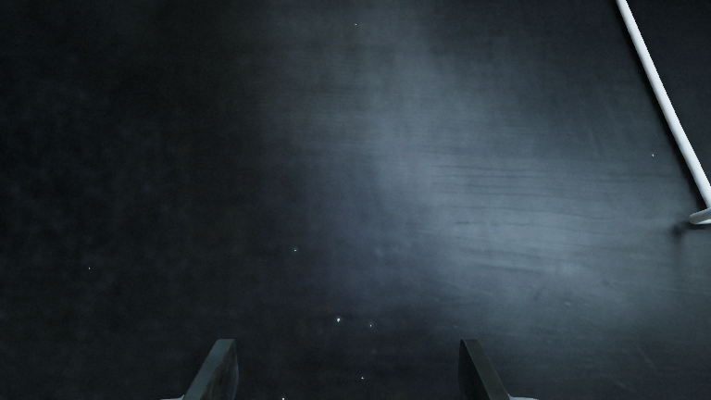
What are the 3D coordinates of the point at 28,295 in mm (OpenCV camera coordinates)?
(-172, 50, 194)

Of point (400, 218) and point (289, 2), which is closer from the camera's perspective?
point (400, 218)

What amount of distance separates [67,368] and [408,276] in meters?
0.176

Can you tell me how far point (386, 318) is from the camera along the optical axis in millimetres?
191

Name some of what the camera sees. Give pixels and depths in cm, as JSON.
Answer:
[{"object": "white wire shelf rack", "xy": [692, 163], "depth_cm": 21.6}]

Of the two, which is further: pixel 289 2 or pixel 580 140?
pixel 289 2

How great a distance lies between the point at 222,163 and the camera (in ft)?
0.733

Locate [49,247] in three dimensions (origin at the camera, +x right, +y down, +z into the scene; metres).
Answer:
(-0.169, 0.026, 0.204)

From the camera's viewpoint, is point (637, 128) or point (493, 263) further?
point (637, 128)

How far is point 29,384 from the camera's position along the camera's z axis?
0.179 metres

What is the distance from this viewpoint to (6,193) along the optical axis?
0.708 ft

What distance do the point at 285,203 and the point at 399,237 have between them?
0.224ft

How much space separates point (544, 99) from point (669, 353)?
0.513 feet

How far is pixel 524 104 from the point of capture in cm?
23.9

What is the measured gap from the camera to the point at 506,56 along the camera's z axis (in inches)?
10.00

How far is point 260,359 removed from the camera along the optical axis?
0.601ft

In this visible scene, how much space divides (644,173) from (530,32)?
0.121m

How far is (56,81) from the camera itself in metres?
0.245
